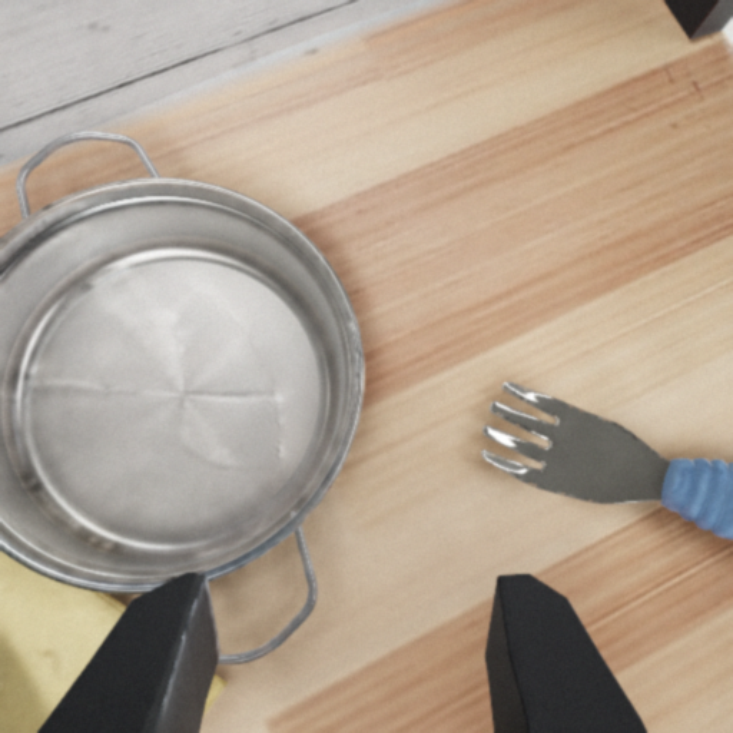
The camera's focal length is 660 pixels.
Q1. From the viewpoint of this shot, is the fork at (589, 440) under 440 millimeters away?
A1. Yes.

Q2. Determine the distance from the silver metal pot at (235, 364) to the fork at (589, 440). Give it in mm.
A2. 101

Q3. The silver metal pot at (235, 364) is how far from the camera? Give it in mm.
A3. 183

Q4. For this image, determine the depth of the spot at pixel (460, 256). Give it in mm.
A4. 196

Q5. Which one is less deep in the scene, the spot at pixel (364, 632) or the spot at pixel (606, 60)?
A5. spot at pixel (364, 632)

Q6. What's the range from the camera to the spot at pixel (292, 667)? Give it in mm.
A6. 167

